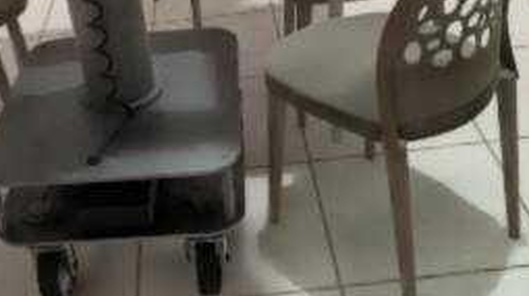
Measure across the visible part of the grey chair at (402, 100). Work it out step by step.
Actual size ≈ 54.6 cm
Opposite edges: (265, 82), (516, 115)
Size in the image = √((516 - 265)² + (115 - 82)²) = 253 px
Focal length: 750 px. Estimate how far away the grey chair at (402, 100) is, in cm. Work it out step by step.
Depth = focal length × actual size / size in the image = 750 × 54.6 / 253 = 161.9 cm
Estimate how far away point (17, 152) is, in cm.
154.5
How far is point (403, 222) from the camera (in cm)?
146.3
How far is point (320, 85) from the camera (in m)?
1.554
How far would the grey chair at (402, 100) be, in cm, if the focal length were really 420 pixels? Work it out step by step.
Depth = focal length × actual size / size in the image = 420 × 54.6 / 253 = 90.6 cm
